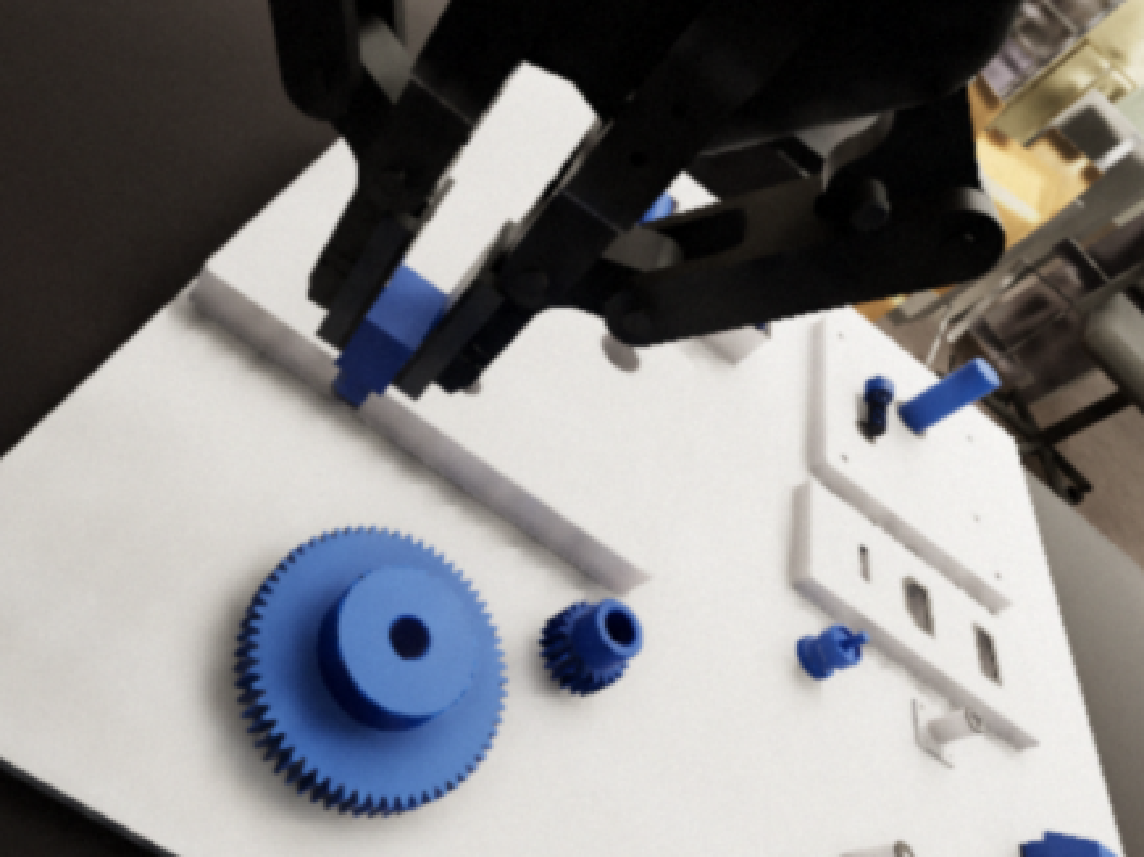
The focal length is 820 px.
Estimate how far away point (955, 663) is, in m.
0.300
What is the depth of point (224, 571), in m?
0.182
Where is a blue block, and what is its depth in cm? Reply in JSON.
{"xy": [385, 353], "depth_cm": 16.3}
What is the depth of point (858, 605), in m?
0.288
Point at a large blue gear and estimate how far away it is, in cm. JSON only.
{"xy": [372, 624], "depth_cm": 17.1}
